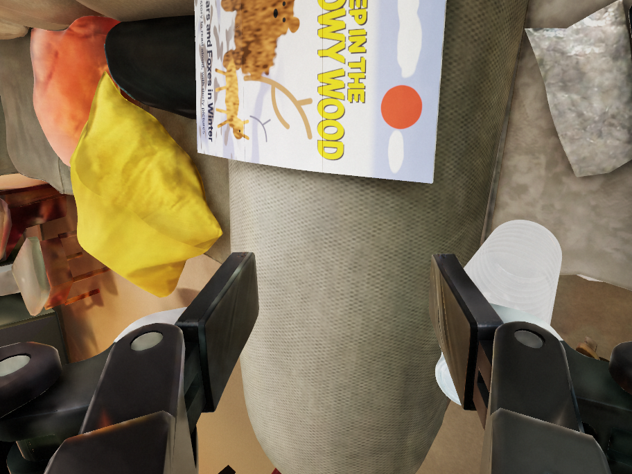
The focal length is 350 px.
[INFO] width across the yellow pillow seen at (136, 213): 0.335 meters.
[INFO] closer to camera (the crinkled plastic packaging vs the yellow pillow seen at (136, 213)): The crinkled plastic packaging.
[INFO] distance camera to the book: 0.229 meters.
